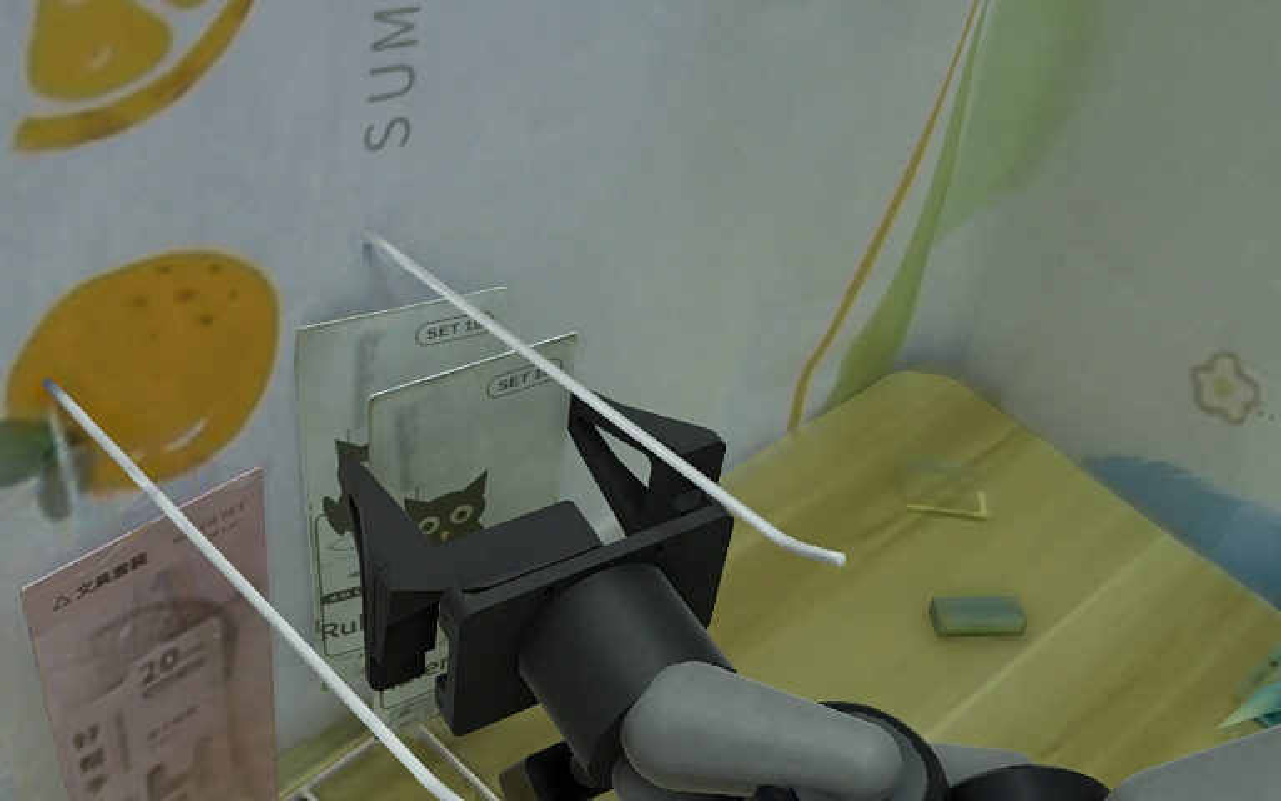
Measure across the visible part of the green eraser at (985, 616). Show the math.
Physical span: about 5.0 cm
Edge pixels: (930, 616), (1025, 616)
Span in the image = 1025 - 930 = 95 px
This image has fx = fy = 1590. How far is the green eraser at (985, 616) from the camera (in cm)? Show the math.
Depth = focal length * physical span / span in the image = 1590 * 5.0 / 95 = 83.7 cm
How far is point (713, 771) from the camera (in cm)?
46.3
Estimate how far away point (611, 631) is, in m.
0.488
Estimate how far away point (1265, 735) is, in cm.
44.9
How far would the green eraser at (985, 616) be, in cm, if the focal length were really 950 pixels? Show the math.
Depth = focal length * physical span / span in the image = 950 * 5.0 / 95 = 50.0 cm
